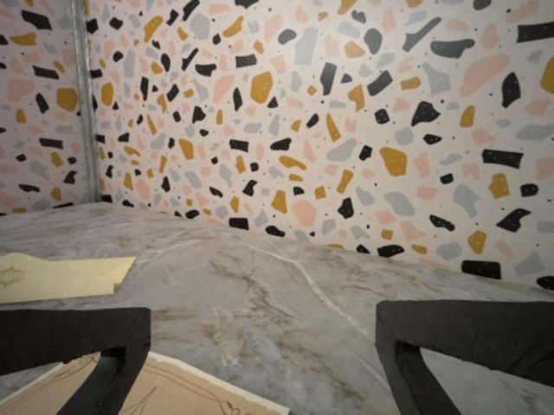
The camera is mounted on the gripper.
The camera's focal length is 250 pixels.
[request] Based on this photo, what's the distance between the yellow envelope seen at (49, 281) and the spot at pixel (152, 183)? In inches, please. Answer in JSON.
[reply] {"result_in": 18.5}
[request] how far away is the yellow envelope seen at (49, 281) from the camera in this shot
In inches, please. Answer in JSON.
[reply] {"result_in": 11.6}
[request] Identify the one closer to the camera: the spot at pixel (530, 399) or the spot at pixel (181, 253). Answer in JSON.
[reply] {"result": "spot at pixel (530, 399)"}
